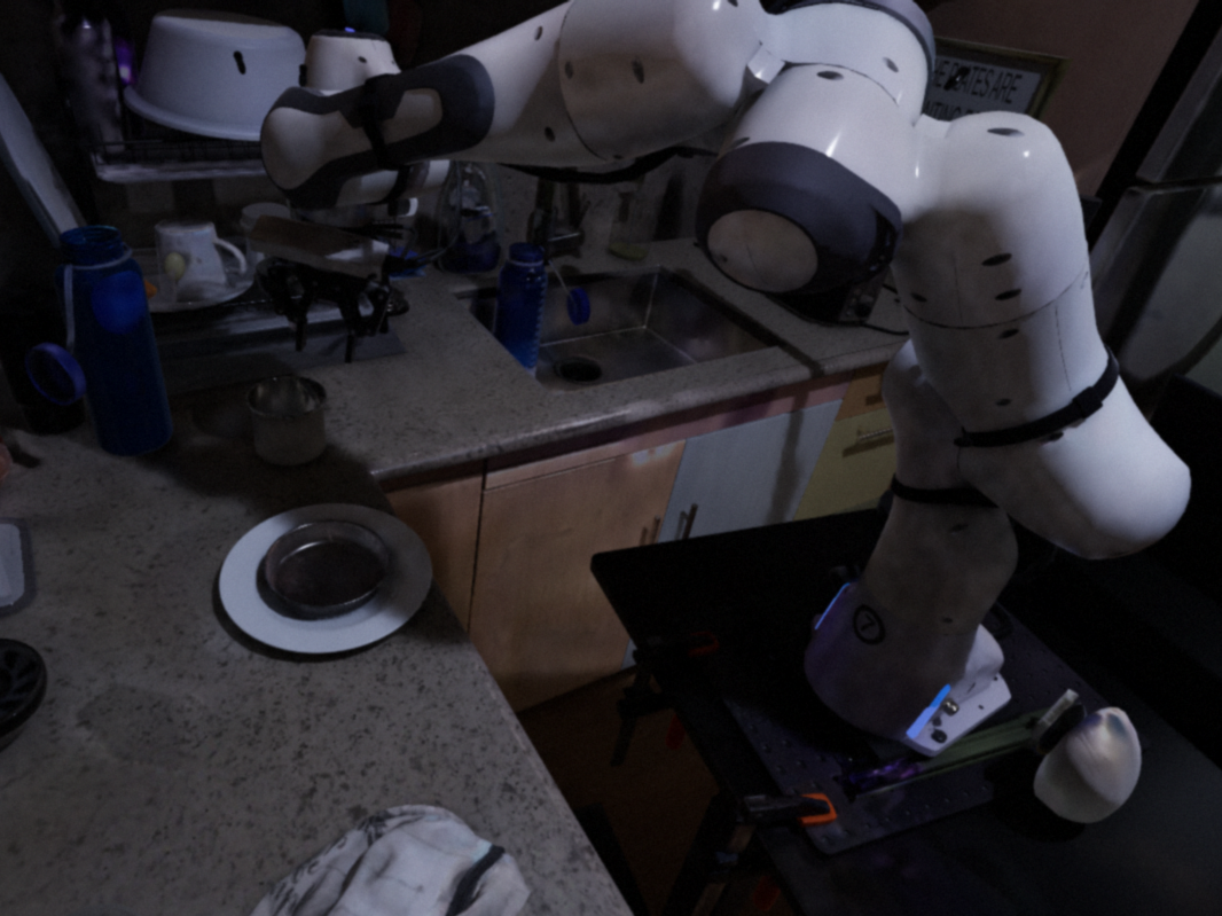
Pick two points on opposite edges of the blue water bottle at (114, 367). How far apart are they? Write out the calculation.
Real span ~ 27.8 cm
Edge pixels: (87, 226), (132, 456)
Span in the image = sqrt((132 - 87)**2 + (456 - 226)**2) = 234 px
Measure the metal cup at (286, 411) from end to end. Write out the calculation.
Real span ~ 12.3 cm
Edge pixels: (286, 376), (286, 465)
Span in the image = 465 - 376 = 89 px
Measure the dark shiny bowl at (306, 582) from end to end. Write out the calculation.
Real span ~ 13.2 cm
Edge pixels: (267, 583), (389, 553)
Span in the image = sqrt((389 - 267)**2 + (583 - 553)**2) = 126 px
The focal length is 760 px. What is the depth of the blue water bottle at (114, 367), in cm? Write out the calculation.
Distance = focal length * real span / span in the image = 760 * 27.8 / 234 = 90.3 cm
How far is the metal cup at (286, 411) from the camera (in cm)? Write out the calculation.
Distance = focal length * real span / span in the image = 760 * 12.3 / 89 = 105.0 cm
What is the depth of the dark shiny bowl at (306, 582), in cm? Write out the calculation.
Distance = focal length * real span / span in the image = 760 * 13.2 / 126 = 79.6 cm
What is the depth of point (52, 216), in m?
0.901
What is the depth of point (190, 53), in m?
0.968
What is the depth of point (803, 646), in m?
0.869
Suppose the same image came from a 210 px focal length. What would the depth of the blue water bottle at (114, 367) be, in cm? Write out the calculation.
Distance = focal length * real span / span in the image = 210 * 27.8 / 234 = 24.9 cm
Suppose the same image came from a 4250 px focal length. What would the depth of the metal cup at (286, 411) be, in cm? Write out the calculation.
Distance = focal length * real span / span in the image = 4250 * 12.3 / 89 = 587.4 cm
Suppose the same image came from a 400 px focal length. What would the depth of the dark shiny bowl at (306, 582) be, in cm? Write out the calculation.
Distance = focal length * real span / span in the image = 400 * 13.2 / 126 = 41.9 cm
